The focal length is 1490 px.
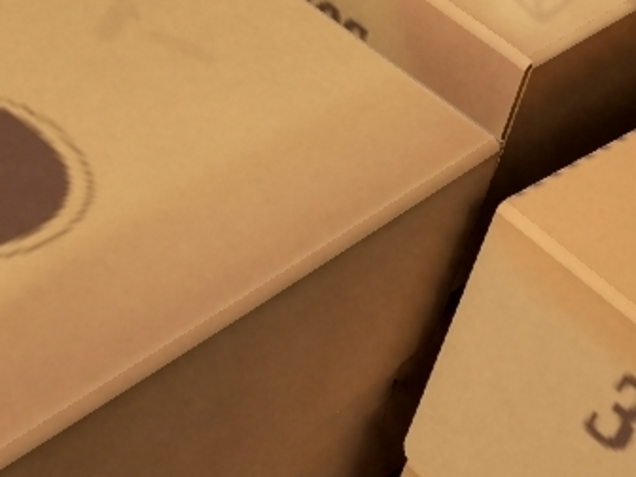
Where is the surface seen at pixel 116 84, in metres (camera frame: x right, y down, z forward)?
(-0.024, -0.019, 0.182)

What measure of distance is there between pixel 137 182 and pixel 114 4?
34mm

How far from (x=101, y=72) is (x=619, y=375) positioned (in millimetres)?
74

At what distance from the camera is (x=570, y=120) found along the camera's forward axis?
0.729 ft

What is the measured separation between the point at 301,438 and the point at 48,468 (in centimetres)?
6.3

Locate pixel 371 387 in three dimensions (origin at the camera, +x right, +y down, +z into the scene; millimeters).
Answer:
(8, 21, 215)

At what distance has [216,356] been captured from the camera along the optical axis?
161 mm

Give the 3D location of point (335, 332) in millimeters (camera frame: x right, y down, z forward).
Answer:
(2, 12, 184)

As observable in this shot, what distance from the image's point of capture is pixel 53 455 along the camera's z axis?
5.75 inches

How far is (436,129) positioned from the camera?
0.619ft

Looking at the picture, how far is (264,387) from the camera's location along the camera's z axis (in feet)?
0.579

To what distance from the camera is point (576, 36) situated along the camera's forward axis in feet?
0.675

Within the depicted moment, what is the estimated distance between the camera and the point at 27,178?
167 mm

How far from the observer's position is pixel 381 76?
0.638 ft

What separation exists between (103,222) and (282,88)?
0.035 m

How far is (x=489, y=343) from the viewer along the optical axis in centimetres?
19.8
